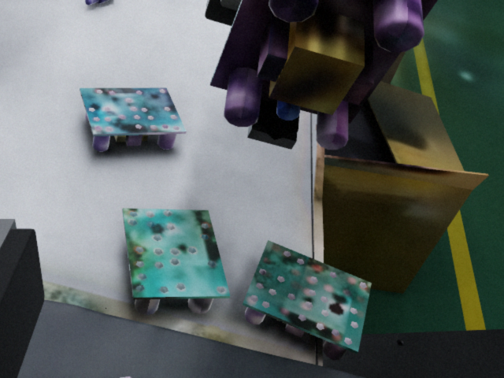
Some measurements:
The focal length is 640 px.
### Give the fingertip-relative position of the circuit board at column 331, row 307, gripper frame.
4.6 centimetres right, 12.7 centimetres down, 15.1 centimetres forward

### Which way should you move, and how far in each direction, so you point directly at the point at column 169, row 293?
2.6 centimetres left, 11.3 centimetres down

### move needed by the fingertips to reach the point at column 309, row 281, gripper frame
3.7 centimetres right, 12.2 centimetres down, 16.3 centimetres forward

